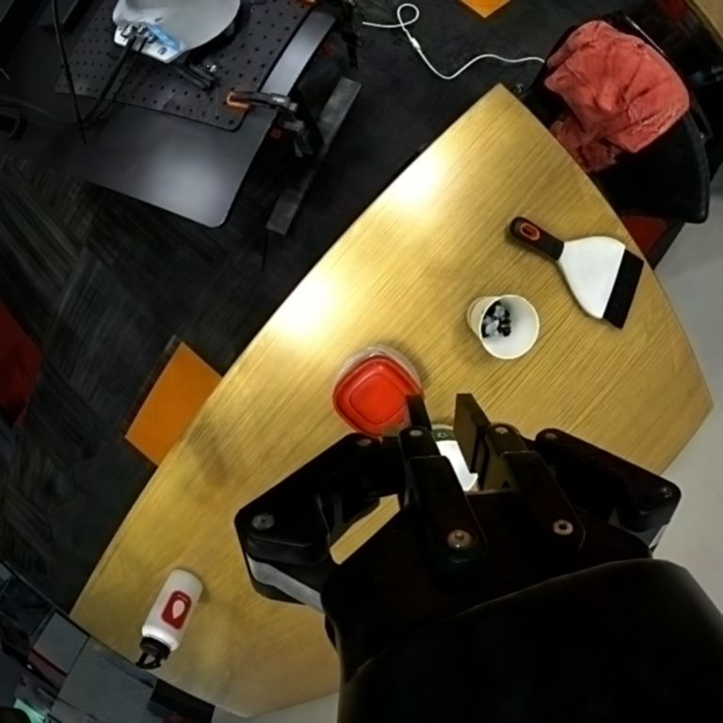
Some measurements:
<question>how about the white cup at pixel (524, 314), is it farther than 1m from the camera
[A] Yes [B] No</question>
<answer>B</answer>
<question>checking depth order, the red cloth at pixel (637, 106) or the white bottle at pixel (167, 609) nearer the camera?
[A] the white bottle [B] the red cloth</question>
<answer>B</answer>
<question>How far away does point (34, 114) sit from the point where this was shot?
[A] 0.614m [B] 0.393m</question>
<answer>B</answer>
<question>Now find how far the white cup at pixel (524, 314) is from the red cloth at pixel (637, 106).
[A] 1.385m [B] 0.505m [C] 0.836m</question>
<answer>B</answer>
